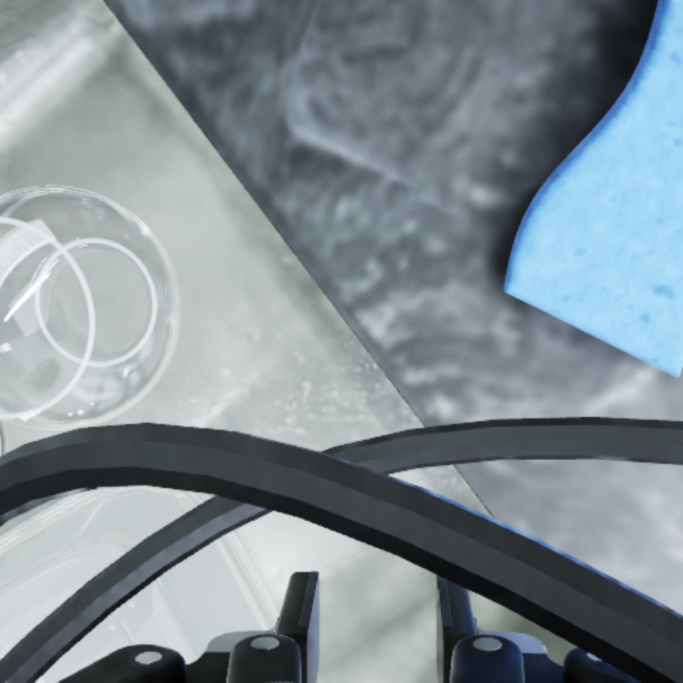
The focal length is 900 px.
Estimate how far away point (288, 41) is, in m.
0.33
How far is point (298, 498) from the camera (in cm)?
6.6
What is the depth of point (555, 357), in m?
0.33
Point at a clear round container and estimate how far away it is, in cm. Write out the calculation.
Position in the image: (83, 278)
Opposite edges: (56, 186), (56, 431)
Span in the image = 431 - 186 = 245 px
Actual span ≈ 11.2 cm
Distance = focal length * actual span / span in the image = 900 * 11.2 / 245 = 41.1 cm
